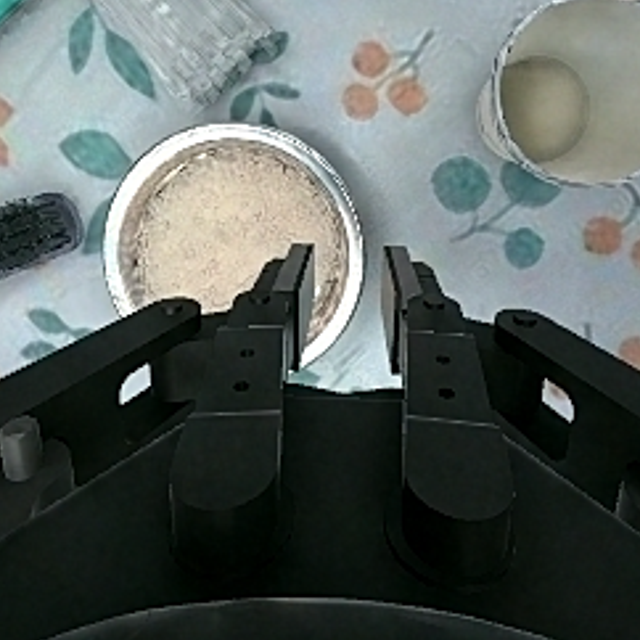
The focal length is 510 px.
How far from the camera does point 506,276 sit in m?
0.279

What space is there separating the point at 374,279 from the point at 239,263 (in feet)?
0.250

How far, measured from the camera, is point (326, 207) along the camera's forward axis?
254mm

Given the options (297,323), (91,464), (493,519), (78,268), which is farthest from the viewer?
(78,268)

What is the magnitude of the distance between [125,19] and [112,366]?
213 millimetres

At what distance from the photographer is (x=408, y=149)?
262 millimetres

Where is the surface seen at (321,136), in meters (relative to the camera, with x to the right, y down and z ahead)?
(0.002, -0.105, 0.265)

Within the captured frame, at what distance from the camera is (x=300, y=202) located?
0.835ft

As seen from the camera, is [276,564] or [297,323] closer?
[276,564]

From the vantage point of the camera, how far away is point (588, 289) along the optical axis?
0.907 ft

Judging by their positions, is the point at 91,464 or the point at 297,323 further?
the point at 297,323

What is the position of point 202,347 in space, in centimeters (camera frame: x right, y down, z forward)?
(-2.4, 0.3, 11.2)

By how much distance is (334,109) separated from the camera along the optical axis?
25.9 centimetres

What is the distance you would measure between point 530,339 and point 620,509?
3.1 centimetres

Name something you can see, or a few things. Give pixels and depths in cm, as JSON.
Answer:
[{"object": "steel bowl", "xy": [136, 207], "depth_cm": 25.7}, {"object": "brush", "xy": [9, 247], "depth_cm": 27.6}, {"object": "paper cup", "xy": [583, 75], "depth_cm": 22.2}]

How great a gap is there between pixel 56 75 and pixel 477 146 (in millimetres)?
242

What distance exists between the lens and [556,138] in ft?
0.791

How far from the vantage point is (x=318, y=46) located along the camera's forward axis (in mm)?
249
